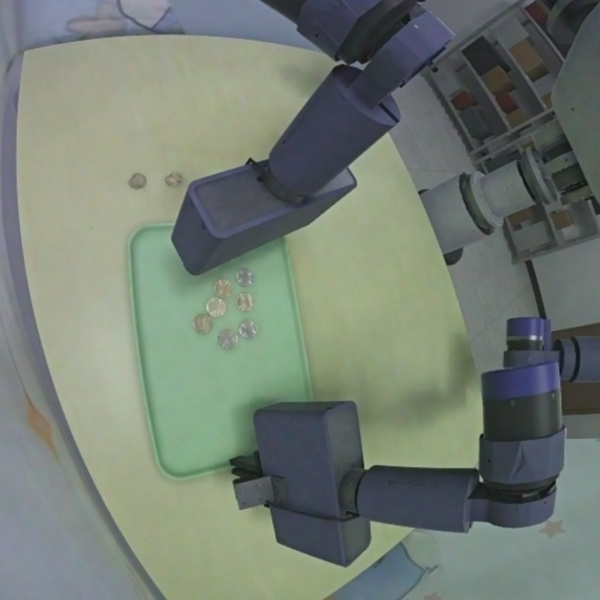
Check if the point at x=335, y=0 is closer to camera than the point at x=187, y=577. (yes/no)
Yes
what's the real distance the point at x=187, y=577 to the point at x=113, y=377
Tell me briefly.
26.5 cm or so.
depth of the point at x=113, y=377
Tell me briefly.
It's roughly 29.6 cm from the lens.
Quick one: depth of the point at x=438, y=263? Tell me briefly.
Maybe 62.7 cm.
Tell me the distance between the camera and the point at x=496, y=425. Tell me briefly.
15.6 cm, roughly.
